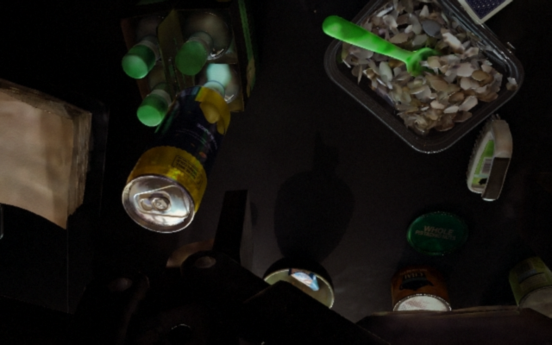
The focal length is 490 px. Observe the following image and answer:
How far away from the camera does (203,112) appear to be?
42.5 cm

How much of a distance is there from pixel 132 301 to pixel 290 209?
64.5cm

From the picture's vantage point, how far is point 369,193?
70.9 centimetres

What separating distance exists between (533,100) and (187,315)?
601mm

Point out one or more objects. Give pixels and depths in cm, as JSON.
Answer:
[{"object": "white scrub brush", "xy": [486, 161], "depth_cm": 62.2}, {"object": "green lid", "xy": [428, 237], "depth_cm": 73.5}]

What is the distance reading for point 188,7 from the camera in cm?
47.8

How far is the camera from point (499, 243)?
28.79 inches

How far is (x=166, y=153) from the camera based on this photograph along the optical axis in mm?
366

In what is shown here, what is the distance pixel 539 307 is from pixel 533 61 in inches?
14.29

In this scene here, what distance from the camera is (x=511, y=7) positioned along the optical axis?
54.0 cm

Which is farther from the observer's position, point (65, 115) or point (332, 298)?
point (332, 298)

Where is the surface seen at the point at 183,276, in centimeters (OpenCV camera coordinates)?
(-2.1, 2.3, 11.1)

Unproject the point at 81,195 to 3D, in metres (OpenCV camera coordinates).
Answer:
(-0.284, 0.033, 0.721)

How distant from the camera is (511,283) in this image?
0.753 metres

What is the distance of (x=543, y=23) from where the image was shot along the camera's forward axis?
0.545m

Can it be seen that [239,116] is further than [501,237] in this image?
No

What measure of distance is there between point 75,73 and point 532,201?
2.067 feet

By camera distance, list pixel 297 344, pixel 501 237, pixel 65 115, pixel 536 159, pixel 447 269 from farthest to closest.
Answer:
pixel 447 269 > pixel 501 237 > pixel 536 159 > pixel 65 115 > pixel 297 344
